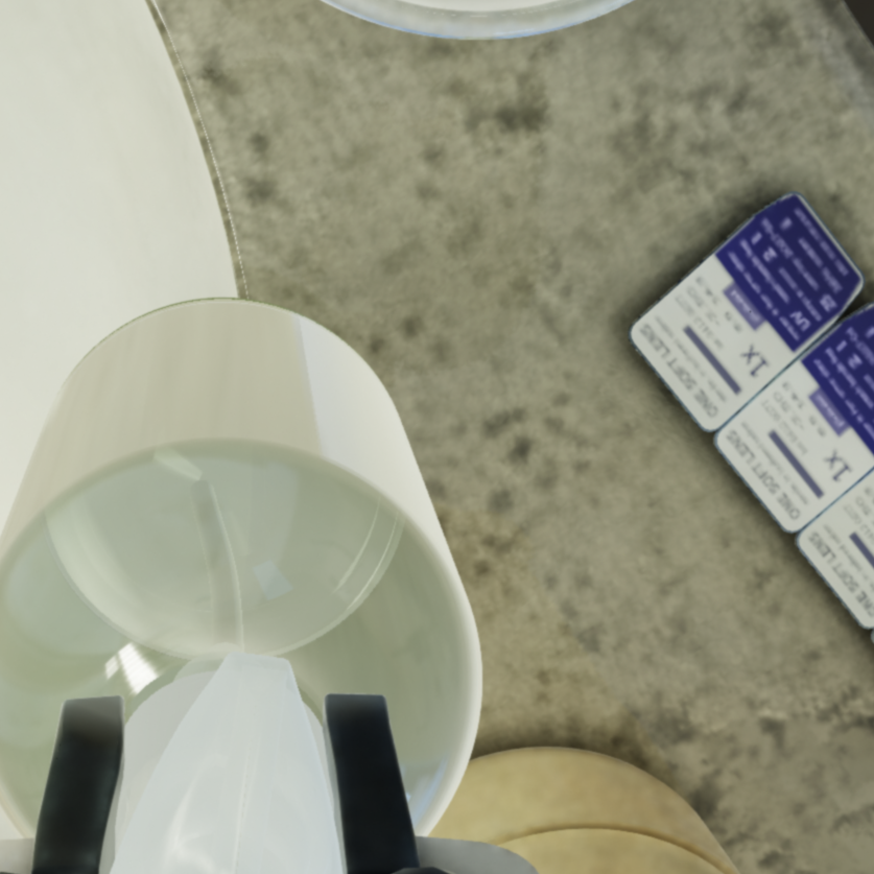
Should the hand be moved left or right to match up with the purple white packet strip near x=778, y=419? right
Does the TCP fall short of the purple white packet strip after 10 centimeters along its heading? (yes/no) Yes.
